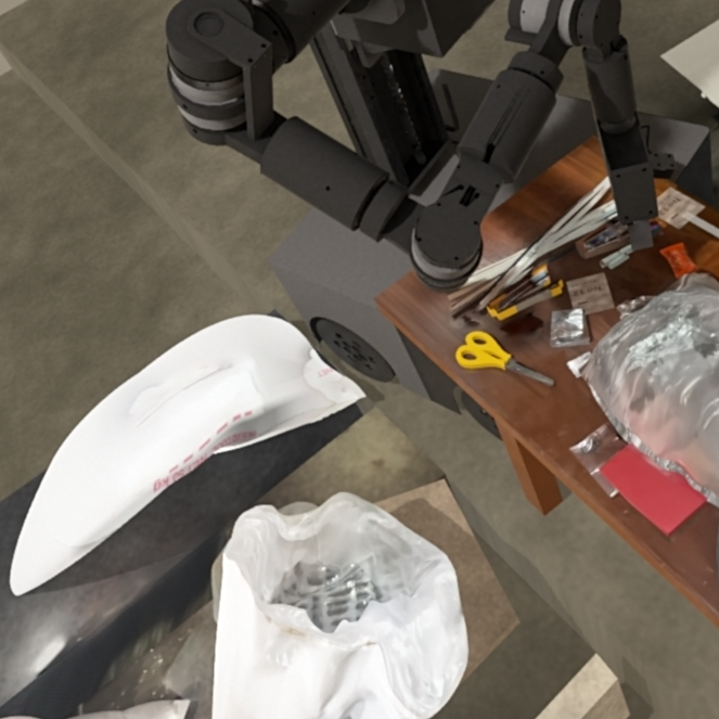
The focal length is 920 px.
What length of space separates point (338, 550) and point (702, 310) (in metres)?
0.66

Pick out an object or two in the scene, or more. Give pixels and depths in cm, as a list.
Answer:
- white sack [85,505]: 152.0 cm

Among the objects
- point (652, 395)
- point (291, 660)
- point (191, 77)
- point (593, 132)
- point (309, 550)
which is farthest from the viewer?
point (593, 132)

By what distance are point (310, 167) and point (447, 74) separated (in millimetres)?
937

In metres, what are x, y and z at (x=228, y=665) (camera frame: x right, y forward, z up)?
(-0.180, 1.297, -0.417)

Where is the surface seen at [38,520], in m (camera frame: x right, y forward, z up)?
(-0.538, 1.565, -0.267)

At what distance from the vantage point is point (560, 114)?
161.4 cm

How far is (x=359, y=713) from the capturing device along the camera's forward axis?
1.34 meters

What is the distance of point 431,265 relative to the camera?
918mm

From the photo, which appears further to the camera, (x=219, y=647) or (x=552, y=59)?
(x=219, y=647)

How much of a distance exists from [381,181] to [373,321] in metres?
0.59

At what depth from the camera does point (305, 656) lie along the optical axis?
3.963 feet

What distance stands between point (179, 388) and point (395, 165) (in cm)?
52.5

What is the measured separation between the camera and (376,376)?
1.78m

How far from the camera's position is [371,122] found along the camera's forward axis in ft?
4.72

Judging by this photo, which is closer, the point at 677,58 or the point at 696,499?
the point at 696,499

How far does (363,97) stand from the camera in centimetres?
139.9

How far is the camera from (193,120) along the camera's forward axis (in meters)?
0.95
